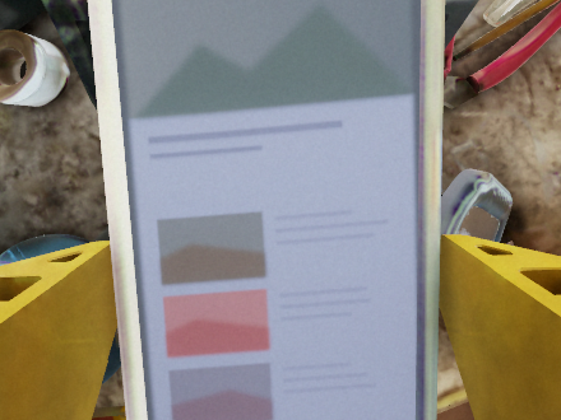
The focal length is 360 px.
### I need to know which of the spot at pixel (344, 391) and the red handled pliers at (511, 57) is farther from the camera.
red handled pliers at (511, 57)

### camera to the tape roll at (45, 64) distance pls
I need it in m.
0.245

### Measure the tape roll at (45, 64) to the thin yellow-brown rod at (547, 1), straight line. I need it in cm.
37.1

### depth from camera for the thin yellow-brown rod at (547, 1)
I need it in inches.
10.3

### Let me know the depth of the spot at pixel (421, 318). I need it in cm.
9.1

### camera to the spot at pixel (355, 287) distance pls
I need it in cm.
8.9

